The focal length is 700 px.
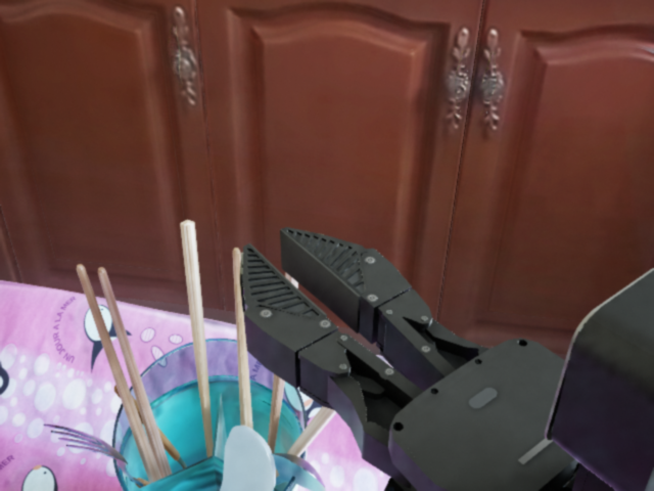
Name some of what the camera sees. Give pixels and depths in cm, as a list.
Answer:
- fork [102, 446]: 40.7 cm
- white spoon [249, 455]: 45.1 cm
- wooden chopstick [150, 426]: 46.9 cm

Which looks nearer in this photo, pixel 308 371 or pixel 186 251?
pixel 308 371

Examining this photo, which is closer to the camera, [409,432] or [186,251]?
[409,432]

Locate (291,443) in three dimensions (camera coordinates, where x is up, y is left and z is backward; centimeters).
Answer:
(-14.0, 2.5, -50.1)

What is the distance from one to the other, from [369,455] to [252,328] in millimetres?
79

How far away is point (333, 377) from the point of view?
29.6 cm

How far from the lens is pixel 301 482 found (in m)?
0.437

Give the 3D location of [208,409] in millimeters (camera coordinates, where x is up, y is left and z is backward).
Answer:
(-119, 86, -512)

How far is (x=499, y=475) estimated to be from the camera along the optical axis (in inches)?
9.42

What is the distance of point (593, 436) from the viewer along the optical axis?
0.571 ft

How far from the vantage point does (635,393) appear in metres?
0.158

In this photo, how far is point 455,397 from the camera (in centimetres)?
26.6

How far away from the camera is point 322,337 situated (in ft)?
1.020

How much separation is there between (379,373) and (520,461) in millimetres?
70

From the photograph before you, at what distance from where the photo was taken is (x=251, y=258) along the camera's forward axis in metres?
0.353

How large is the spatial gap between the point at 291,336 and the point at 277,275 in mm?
41

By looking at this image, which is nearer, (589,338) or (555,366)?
(589,338)

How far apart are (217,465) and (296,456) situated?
3.25 inches
